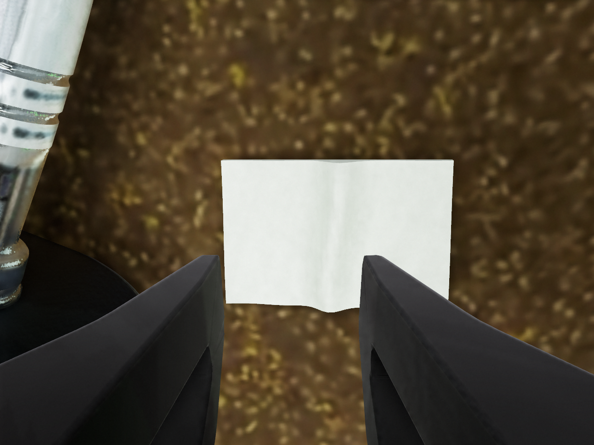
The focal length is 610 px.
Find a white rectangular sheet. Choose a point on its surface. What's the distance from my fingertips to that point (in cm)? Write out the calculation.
Where the fingertips would meet: pixel (291, 290), depth ≈ 9.6 cm
White rectangular sheet: pixel (270, 210), depth ≈ 20.6 cm
Forward = object depth - fingertip depth = 20.6 - 9.6 = 11.0 cm
Right of the fingertips ≈ -0.8 cm
Down from the fingertips ≈ -1.5 cm
Total distance = sqrt(forward^2 + right^2 + down^2) = sqrt(11.0^2 + (-0.8)^2 + (-1.5)^2) = 11.1 cm
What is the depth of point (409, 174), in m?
0.20
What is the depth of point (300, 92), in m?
0.20
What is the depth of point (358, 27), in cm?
19.5
